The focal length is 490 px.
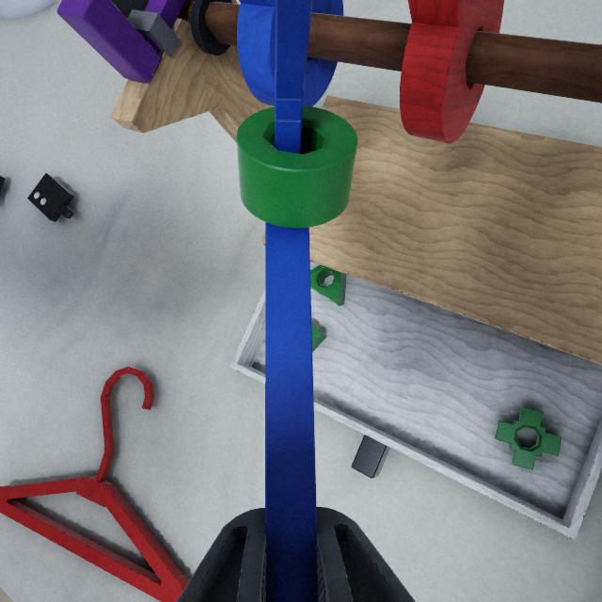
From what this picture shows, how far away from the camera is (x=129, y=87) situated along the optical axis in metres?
0.192

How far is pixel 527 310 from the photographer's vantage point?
253 mm

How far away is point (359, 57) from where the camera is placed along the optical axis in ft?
0.565

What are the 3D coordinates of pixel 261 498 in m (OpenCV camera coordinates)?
(-0.026, 0.130, 0.323)

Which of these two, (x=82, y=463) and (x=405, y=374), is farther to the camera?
(x=82, y=463)

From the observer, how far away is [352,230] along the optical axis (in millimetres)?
299

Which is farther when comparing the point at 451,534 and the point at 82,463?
the point at 82,463

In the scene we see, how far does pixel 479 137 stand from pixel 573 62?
0.154m

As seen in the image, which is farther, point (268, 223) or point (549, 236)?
point (549, 236)

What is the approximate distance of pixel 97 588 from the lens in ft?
1.150

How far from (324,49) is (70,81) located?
1.378ft

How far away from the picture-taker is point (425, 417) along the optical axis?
284 millimetres

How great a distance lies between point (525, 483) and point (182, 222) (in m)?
0.306

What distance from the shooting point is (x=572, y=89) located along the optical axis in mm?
143

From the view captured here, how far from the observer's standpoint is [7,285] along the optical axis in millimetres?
461

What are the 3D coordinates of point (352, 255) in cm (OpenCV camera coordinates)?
(3.1, -2.8, 29.5)

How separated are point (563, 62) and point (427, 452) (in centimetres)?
21.0
